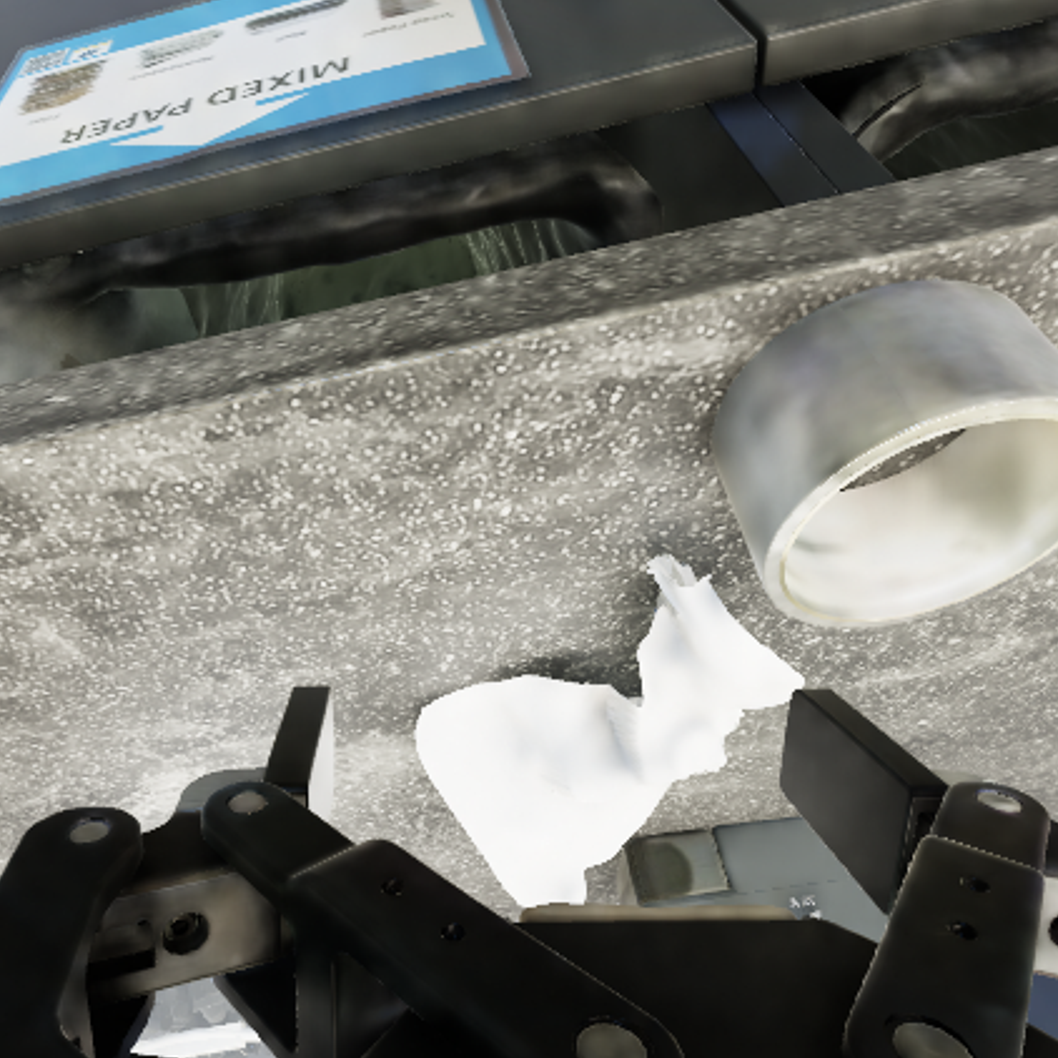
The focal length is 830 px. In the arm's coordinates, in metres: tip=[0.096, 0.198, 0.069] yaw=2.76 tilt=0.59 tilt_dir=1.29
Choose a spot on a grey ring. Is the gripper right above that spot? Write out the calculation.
Grey ring: at (989, 500)
Where the gripper would land: (484, 395)
Error right in the image ≈ 0.148 m
Error up in the image ≈ -0.022 m
Image right, in the arm's axes = (cos(yaw), sin(yaw)) = (cos(2.76), sin(2.76)) = (-0.928, 0.372)
Image up, in the arm's axes = (-sin(yaw), cos(yaw)) = (-0.372, -0.928)
Move = error right · image right + error up · image up = 0.148 · (-0.928, 0.372) + (-0.022) · (-0.372, -0.928) = (-0.129, 0.075) m
New position = tip + move = (0.096, 0.198) + (-0.129, 0.075) = (-0.033, 0.273) m
Length of the move = √((-0.129)² + 0.075²) = 0.149 m
Lined up (within 0.02 m)? 0.149 ≥ 0.02, so no
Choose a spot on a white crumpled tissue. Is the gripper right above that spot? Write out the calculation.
White crumpled tissue: at (540, 811)
Where the gripper would land: (484, 395)
Error right in the image ≈ 0.034 m
Error up in the image ≈ -0.187 m
Image right, in the arm's axes = (cos(yaw), sin(yaw)) = (cos(2.76), sin(2.76)) = (-0.928, 0.372)
Image up, in the arm's axes = (-sin(yaw), cos(yaw)) = (-0.372, -0.928)
Move = error right · image right + error up · image up = 0.034 · (-0.928, 0.372) + (-0.187) · (-0.372, -0.928) = (0.038, 0.186) m
New position = tip + move = (0.096, 0.198) + (0.038, 0.186) = (0.134, 0.384) m
Length of the move = √(0.038² + 0.186²) = 0.190 m
Lined up (within 0.02 m)? 0.190 ≥ 0.02, so no
